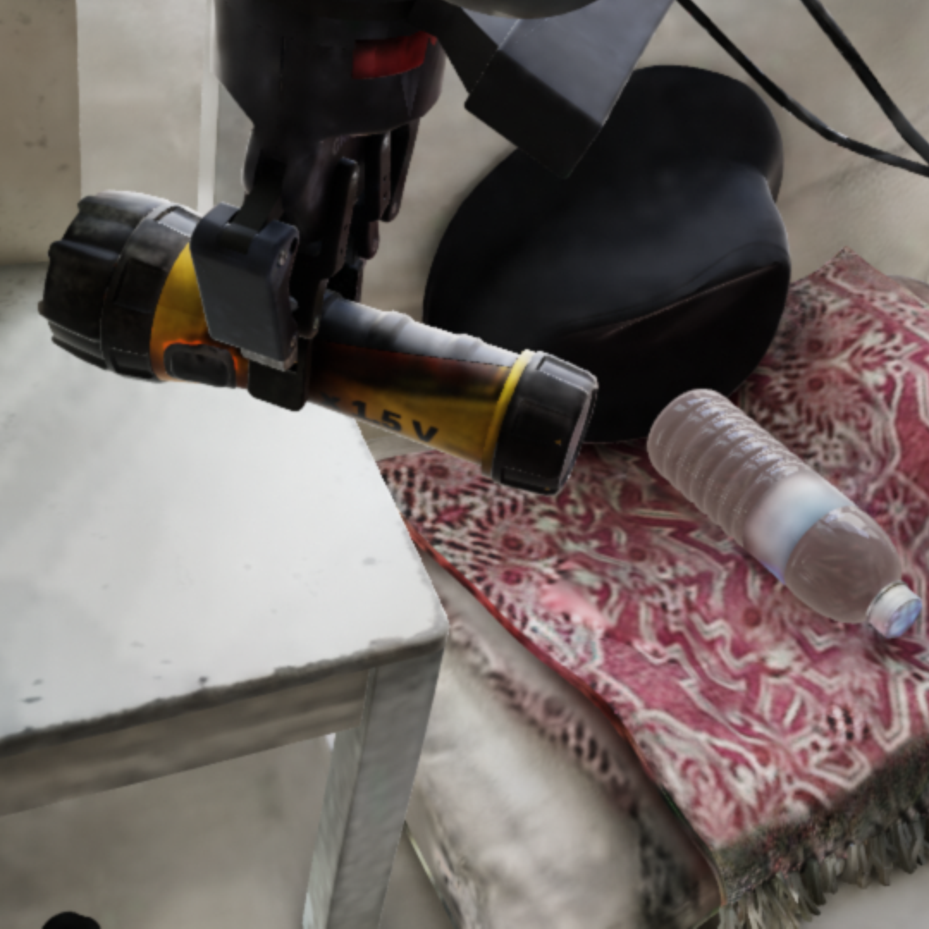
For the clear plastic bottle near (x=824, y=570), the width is 61 mm.
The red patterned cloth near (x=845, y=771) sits 785 mm from the camera.
